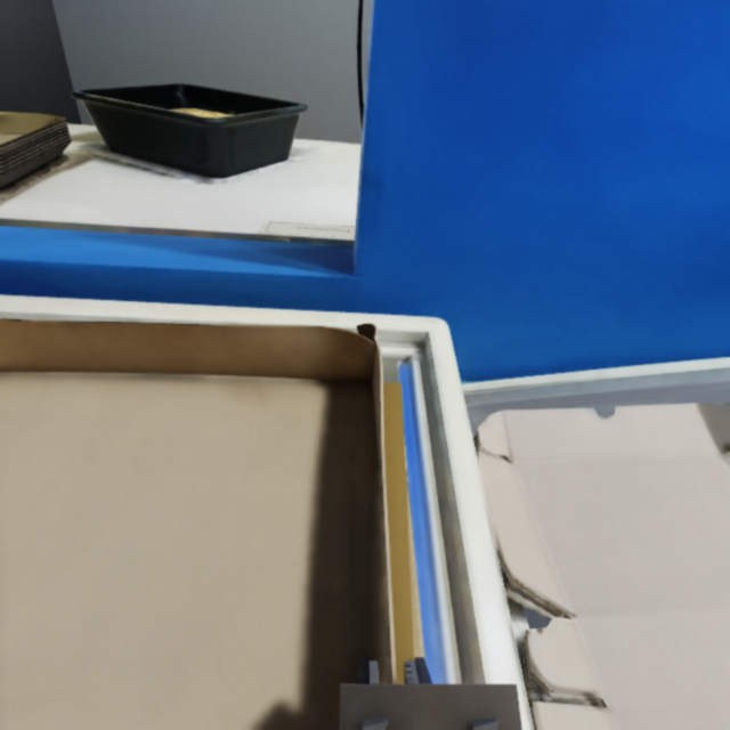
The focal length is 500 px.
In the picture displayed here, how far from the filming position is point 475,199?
1.730 ft

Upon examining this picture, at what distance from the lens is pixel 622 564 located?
16.60 inches

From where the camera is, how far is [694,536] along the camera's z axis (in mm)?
441

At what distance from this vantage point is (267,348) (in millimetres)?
315

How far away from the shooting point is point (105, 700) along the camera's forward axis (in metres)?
0.203

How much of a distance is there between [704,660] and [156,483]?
0.399 m

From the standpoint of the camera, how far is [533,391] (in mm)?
646

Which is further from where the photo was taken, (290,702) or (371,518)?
(371,518)

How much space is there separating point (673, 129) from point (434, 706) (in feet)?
1.920

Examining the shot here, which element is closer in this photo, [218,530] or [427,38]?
[218,530]

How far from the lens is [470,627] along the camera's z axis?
352 mm

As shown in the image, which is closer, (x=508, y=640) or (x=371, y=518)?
(x=371, y=518)

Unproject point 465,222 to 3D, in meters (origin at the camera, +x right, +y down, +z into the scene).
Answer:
(0.110, -0.155, 0.542)

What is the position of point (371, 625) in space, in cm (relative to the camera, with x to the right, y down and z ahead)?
(0.3, 11.9, 22.7)

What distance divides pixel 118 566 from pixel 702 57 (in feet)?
2.016

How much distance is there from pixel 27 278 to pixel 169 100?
0.765 metres

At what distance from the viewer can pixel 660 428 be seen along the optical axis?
541 millimetres
